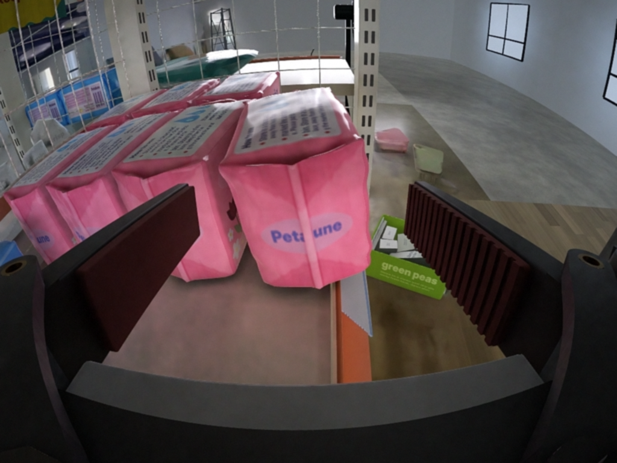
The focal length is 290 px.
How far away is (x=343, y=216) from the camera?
0.533ft

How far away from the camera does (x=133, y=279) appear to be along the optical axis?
63mm

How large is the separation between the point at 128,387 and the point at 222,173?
133mm

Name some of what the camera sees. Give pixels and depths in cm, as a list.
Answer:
- blue pack [56,111]: 41.5 cm
- pink pad pack [284,167]: 13.6 cm

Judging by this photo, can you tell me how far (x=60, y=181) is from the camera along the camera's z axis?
165 mm

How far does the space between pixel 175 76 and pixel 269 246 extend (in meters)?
0.451

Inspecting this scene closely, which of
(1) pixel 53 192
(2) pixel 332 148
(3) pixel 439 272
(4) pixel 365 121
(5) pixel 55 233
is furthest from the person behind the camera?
(4) pixel 365 121

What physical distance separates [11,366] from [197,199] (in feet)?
0.525

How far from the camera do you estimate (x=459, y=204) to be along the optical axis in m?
0.081

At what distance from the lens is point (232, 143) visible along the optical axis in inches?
6.41

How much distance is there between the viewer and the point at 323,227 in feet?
0.535

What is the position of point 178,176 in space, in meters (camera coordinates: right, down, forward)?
(-0.075, -0.031, 0.155)

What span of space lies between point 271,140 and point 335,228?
0.201ft

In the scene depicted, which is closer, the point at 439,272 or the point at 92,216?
the point at 439,272

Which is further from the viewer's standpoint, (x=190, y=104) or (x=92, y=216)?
(x=190, y=104)

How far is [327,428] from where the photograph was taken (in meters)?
0.020

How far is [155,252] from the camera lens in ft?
0.249

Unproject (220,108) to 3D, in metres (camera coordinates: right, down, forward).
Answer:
(-0.075, -0.104, 0.224)
